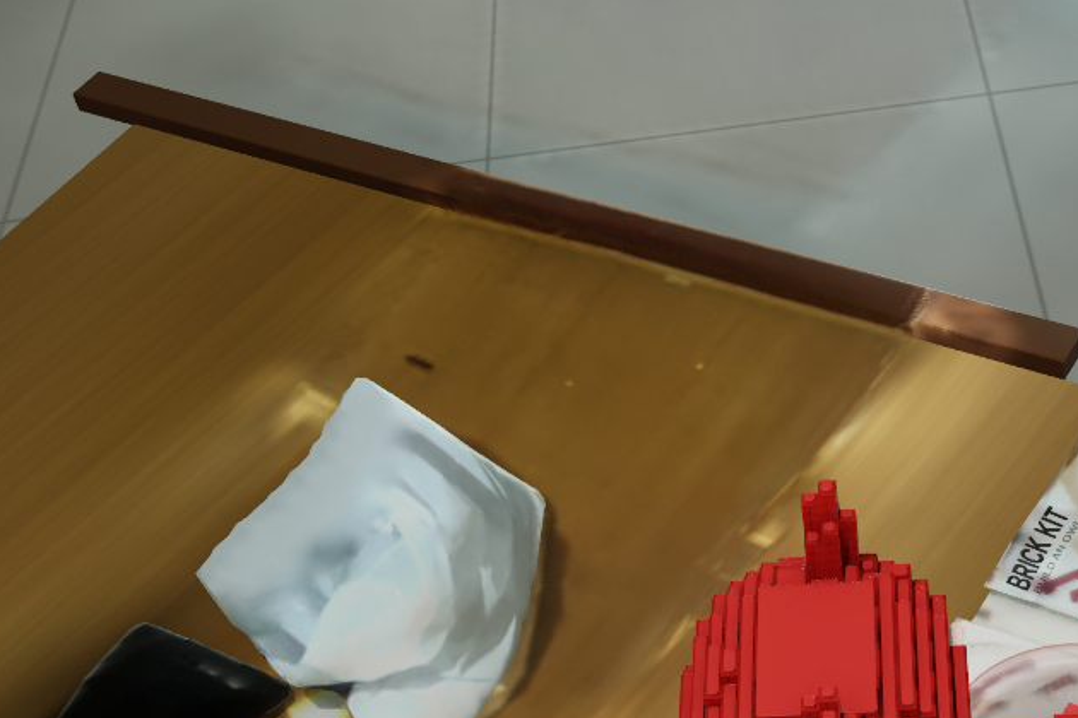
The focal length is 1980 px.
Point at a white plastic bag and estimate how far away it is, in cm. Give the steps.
Location: (392, 578)
Endpoints: (284, 480), (508, 666)
Size in the image = sqrt((508 - 284)^2 + (666 - 480)^2) = 291 px
Real size: about 28.7 cm
Distance from the camera = focal length * real size / size in the image = 1980 * 28.7 / 291 = 195.3 cm
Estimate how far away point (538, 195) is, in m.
2.502
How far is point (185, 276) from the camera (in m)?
2.486
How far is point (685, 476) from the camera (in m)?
2.132
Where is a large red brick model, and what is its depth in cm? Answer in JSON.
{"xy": [832, 712], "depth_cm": 81.0}
